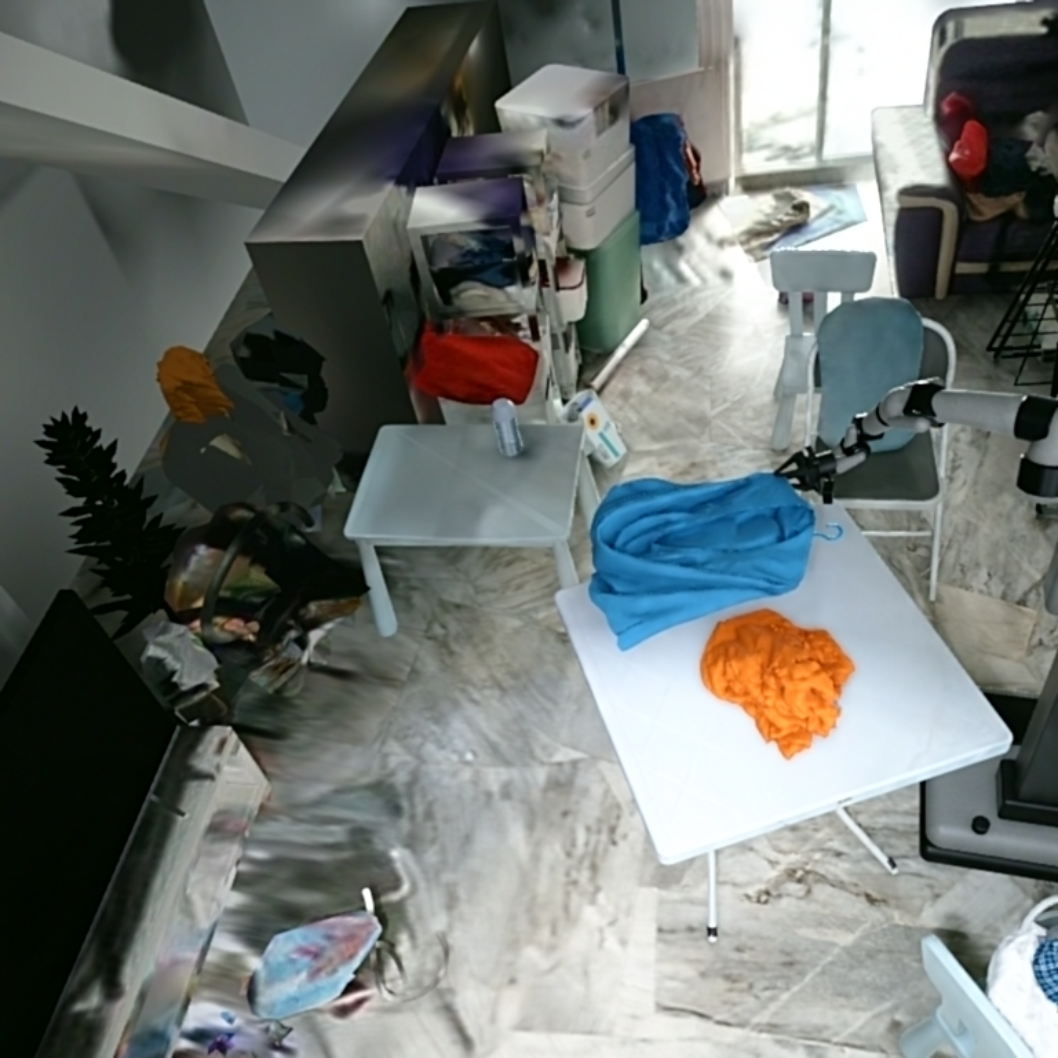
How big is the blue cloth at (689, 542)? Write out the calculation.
Real span: about 52.0 cm
Opposite edges: (592, 578), (806, 501)
Apparent span = sqrt((806 - 592)^2 + (578 - 501)^2) = 227 px
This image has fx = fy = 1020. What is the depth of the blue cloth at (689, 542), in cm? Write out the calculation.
Depth = focal length * real span / apparent span = 1020 * 52.0 / 227 = 233.7 cm
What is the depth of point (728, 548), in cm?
232.1
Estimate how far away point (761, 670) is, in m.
2.164
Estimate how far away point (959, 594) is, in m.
3.195
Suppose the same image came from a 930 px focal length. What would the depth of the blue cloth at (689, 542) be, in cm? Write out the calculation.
Depth = focal length * real span / apparent span = 930 * 52.0 / 227 = 213.0 cm
